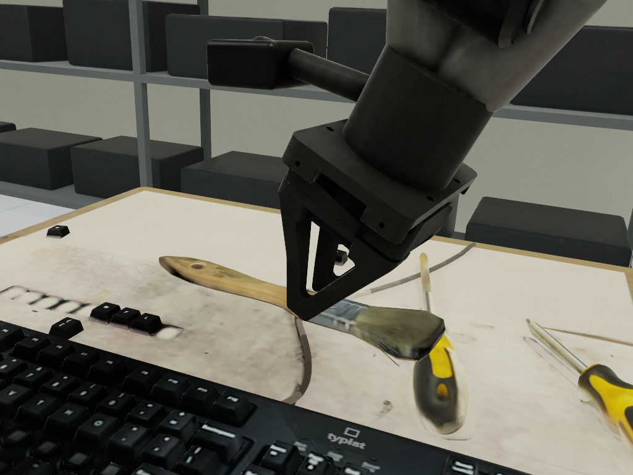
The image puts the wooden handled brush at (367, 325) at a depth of 29.9 centimetres.
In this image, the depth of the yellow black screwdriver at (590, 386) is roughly 34.5 centimetres.
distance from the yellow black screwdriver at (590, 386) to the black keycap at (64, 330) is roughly 34.4 centimetres
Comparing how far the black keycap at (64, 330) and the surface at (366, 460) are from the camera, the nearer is the surface at (366, 460).
